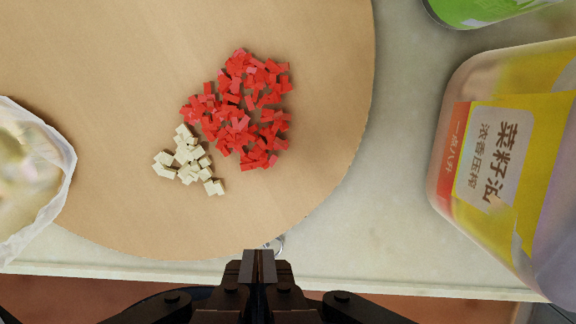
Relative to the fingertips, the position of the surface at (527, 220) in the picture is higher.
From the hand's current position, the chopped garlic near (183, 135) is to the left.
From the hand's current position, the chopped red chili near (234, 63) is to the left.
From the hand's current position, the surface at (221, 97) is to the left.
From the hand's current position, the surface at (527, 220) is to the right.
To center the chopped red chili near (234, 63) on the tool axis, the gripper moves 19 millimetres left and 110 millimetres up.
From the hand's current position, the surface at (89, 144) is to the left.
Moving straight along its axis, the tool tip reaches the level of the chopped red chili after 120 millimetres.
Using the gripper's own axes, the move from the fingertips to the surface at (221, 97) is 30 millimetres left, 87 millimetres up and 131 millimetres forward.
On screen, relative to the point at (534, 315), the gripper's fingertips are higher.
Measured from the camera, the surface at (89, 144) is 278 millimetres away.
